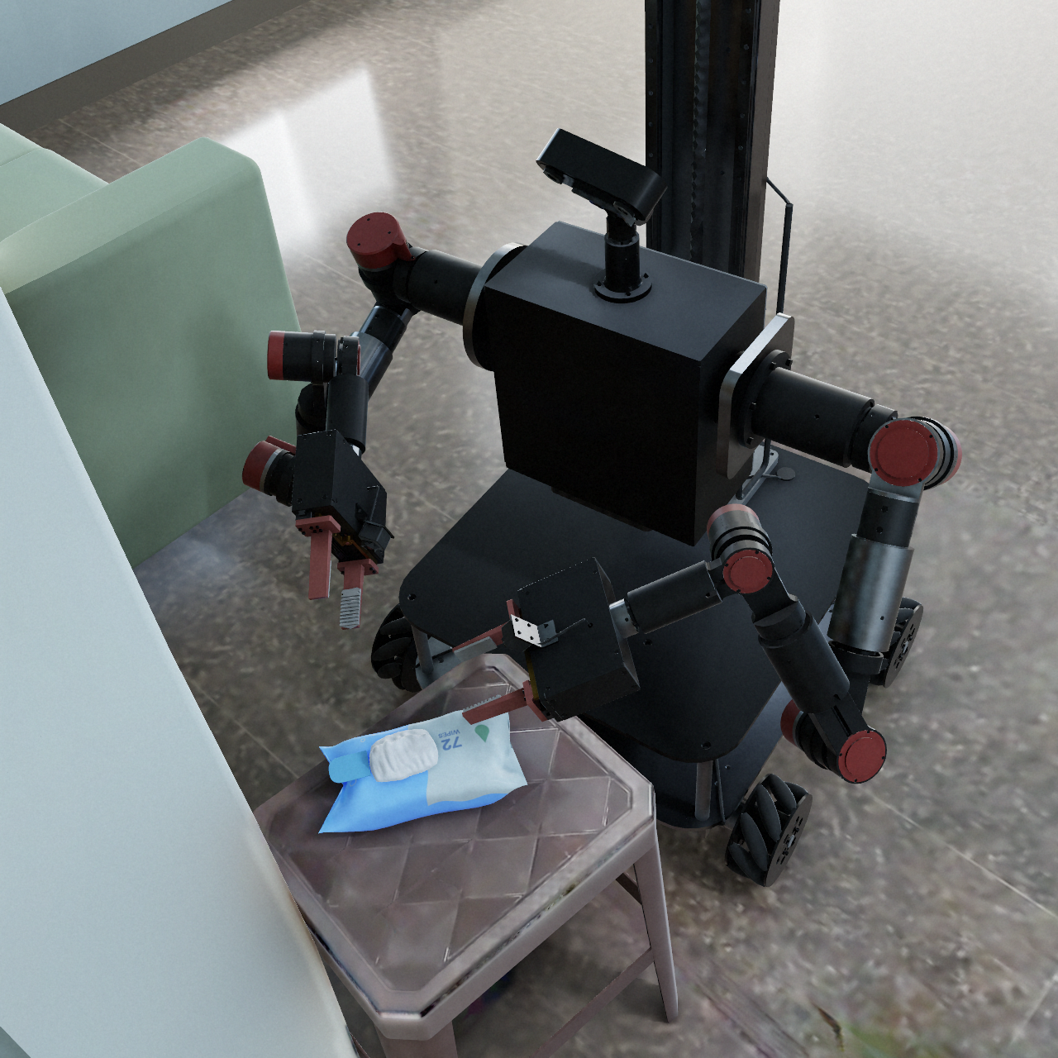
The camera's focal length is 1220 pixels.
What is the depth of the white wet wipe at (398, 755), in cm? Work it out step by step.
Actual size ≈ 7.1 cm
Opposite edges: (369, 765), (435, 743)
Size in pixels = √((435 − 369)² + (765 − 743)²) = 70 px
Depth = focal length × actual size ÷ size in pixels = 1220 × 7.1 ÷ 70 = 123.7 cm
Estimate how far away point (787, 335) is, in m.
1.42
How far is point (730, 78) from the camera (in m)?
1.41
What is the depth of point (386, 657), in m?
1.95
